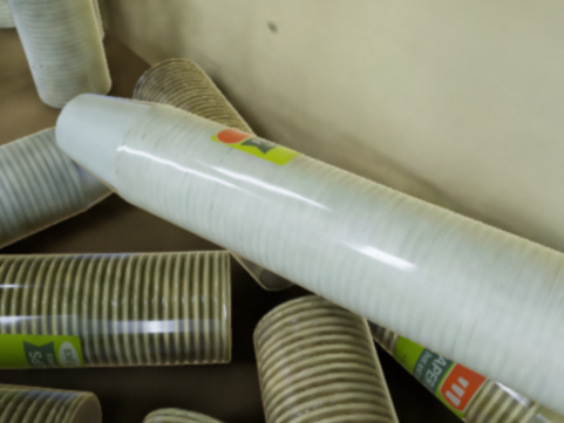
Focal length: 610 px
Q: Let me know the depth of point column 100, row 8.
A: about 50 centimeters
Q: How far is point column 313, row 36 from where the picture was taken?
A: about 30 centimeters
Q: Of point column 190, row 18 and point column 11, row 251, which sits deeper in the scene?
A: point column 190, row 18
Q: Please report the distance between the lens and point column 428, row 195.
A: about 29 centimeters
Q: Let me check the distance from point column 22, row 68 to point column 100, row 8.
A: about 8 centimeters
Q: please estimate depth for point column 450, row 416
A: about 28 centimeters
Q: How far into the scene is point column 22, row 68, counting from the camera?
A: about 47 centimeters
